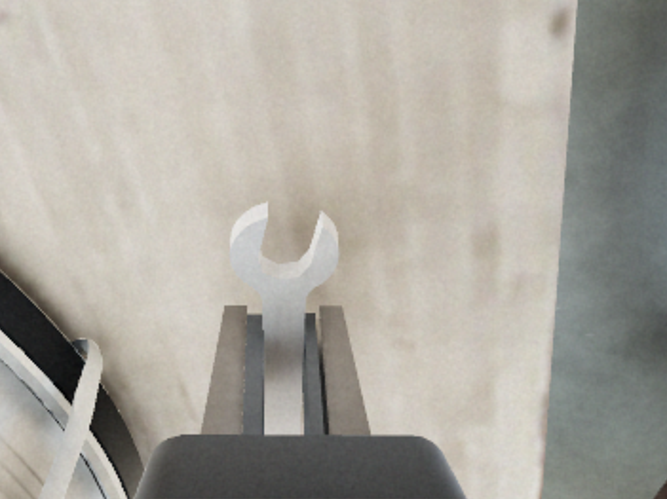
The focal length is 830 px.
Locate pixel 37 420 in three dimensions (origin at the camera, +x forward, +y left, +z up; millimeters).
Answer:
(190, 69, -40)

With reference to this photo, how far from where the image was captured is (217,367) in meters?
0.13

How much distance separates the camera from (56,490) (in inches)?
6.53

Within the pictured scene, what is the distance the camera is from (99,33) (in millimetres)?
144

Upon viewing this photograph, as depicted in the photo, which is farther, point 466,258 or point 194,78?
point 466,258

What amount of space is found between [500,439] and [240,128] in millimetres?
104

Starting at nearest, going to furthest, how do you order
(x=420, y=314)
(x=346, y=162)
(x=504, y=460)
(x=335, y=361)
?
(x=335, y=361)
(x=346, y=162)
(x=420, y=314)
(x=504, y=460)

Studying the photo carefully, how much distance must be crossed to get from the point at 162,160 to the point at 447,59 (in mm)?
58

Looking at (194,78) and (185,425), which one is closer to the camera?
(194,78)

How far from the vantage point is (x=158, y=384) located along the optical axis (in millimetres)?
210

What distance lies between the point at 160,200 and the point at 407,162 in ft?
0.17

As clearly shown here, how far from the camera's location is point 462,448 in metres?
0.21

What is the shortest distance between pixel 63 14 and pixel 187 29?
0.02 meters

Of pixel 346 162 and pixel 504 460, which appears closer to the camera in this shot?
pixel 346 162

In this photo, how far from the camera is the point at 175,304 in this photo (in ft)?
0.62

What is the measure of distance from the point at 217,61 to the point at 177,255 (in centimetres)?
4.9

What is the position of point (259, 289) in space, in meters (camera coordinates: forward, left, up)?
(0.135, 0.012, -0.007)

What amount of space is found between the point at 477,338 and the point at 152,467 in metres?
0.13

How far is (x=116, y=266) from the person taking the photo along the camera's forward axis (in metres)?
0.18

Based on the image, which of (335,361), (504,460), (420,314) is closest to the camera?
(335,361)

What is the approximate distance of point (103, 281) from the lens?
0.19 meters

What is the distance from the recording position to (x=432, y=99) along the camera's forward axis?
14.5 centimetres

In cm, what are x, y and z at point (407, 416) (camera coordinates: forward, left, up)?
(20.5, -1.8, -4.1)
